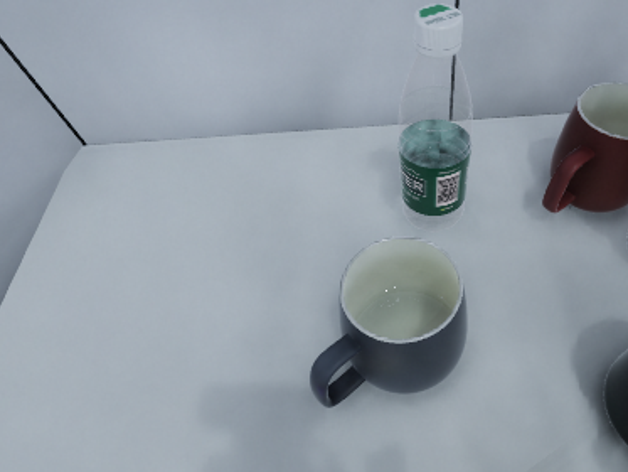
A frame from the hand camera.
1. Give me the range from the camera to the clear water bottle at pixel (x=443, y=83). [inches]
Around 11.4 in.
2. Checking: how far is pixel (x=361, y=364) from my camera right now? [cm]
Roughly 27.7 cm from the viewpoint.
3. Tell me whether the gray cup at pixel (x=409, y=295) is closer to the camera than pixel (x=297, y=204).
yes
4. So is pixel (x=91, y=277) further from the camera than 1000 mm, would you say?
no
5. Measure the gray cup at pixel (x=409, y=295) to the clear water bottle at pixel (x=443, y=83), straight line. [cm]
15.5 cm or so.
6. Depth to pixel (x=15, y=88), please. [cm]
I'd estimate 50.2 cm.
